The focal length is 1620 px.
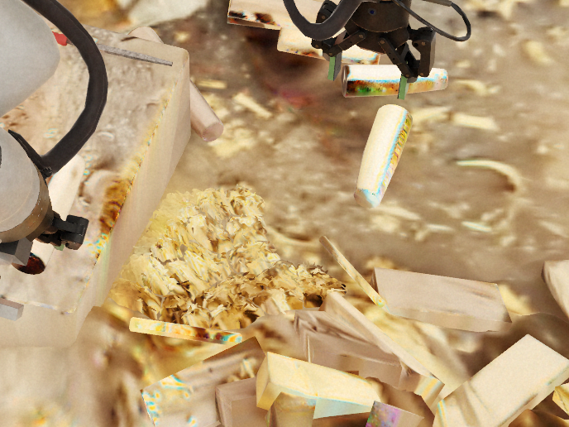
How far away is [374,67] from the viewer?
2209 millimetres

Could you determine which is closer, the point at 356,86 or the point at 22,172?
the point at 22,172

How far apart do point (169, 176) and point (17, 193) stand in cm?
61.9

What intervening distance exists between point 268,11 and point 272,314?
20.01 inches

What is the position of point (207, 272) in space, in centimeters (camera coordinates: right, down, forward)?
(-9.4, 7.2, 198.7)

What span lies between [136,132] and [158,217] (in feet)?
0.41

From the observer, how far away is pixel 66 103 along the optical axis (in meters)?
1.96

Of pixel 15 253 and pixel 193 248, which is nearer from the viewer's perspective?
pixel 15 253

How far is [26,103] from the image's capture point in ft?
6.40

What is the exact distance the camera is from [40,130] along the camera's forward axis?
192.3 cm

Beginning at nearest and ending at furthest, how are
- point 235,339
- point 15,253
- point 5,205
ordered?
point 5,205, point 15,253, point 235,339

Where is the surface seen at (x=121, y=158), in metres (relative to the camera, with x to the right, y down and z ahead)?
(-0.191, -0.064, 1.901)

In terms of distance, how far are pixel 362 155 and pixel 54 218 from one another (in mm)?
573

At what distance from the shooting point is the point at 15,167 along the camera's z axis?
1.45 meters

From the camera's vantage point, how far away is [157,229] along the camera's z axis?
198.3 centimetres

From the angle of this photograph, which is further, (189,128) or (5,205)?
(189,128)

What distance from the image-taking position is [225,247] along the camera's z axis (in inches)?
79.72

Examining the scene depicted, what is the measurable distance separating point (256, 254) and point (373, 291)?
0.16 m

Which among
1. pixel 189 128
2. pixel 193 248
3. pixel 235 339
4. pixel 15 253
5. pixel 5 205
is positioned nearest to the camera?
pixel 5 205

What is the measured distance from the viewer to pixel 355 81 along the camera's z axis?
2.19 m

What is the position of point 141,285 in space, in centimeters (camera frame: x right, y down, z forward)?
(-16.8, 8.4, 190.9)

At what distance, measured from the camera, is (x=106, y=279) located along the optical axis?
74.47 inches

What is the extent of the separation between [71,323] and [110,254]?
13.0 centimetres
